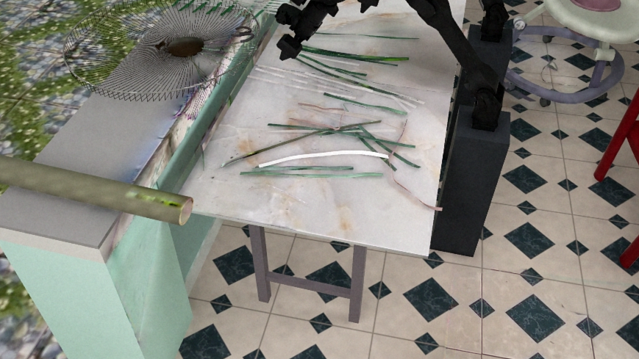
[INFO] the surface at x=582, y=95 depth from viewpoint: 7.6 feet.
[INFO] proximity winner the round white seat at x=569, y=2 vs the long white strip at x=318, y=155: The long white strip.
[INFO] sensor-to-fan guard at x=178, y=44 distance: 5.1 feet.
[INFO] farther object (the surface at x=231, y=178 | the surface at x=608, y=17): The surface at x=608, y=17.
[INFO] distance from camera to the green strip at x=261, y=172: 4.5 feet.
